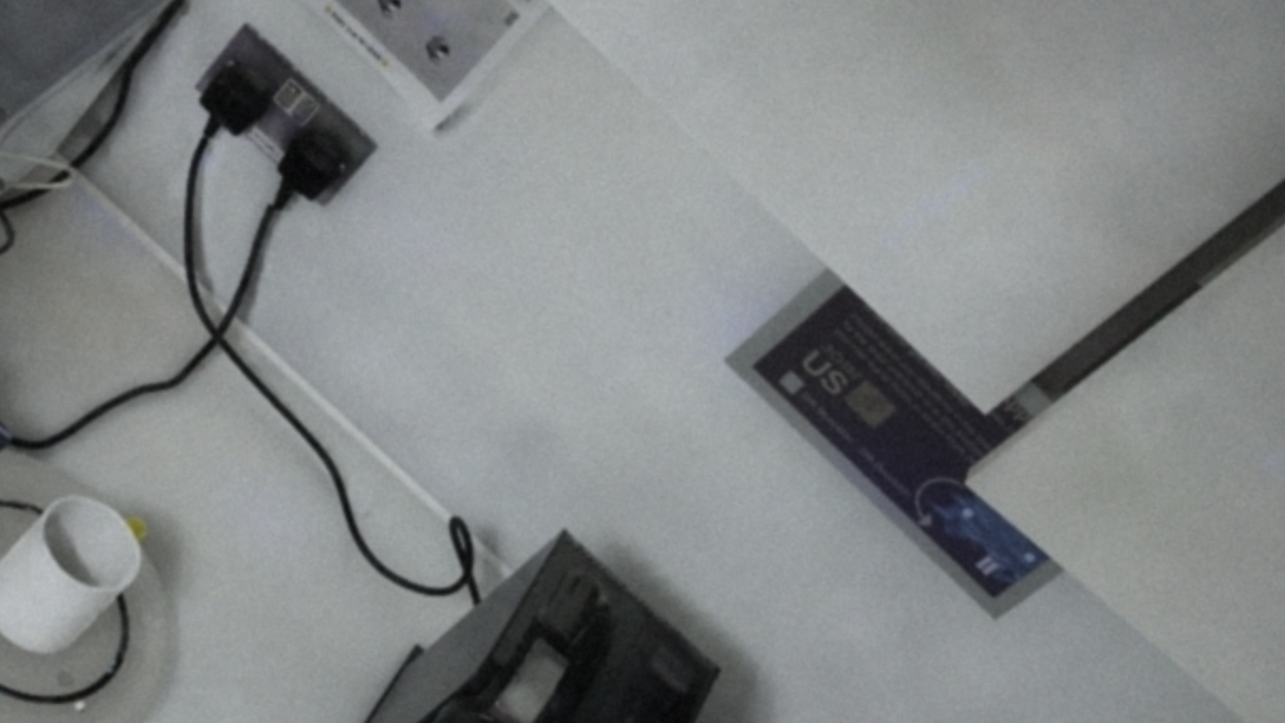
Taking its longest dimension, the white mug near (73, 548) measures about 0.12 metres.
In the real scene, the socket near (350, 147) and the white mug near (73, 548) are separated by 0.42 metres, point to point.
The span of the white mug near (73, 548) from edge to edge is 0.08 metres.
